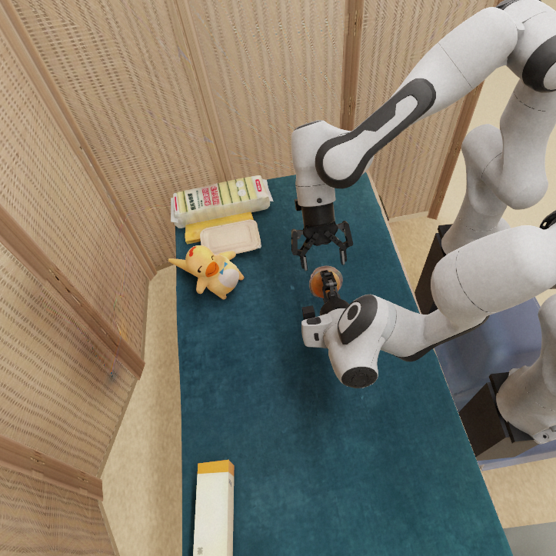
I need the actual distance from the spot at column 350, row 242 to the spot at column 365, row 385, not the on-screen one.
approximately 35.7 centimeters

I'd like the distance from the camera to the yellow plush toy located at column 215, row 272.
approximately 128.7 centimeters

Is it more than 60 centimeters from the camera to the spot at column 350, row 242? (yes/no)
yes

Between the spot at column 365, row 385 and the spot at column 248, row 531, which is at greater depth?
the spot at column 248, row 531

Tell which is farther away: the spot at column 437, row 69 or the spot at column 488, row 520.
the spot at column 488, row 520

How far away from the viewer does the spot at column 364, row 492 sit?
approximately 104.1 centimeters

